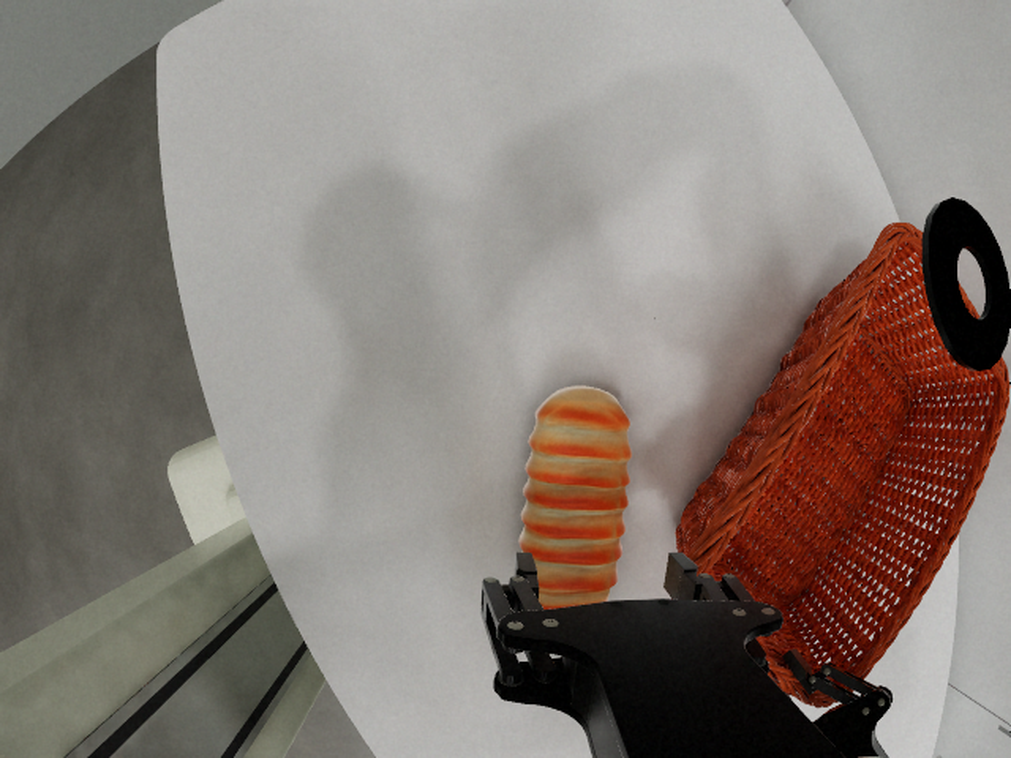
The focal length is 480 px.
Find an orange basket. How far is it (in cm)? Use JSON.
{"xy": [740, 472], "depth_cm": 24.8}
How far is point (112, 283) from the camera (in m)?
1.011
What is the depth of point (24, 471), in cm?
99.3
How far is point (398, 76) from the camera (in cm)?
30.2
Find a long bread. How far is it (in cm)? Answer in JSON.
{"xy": [586, 471], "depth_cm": 26.1}
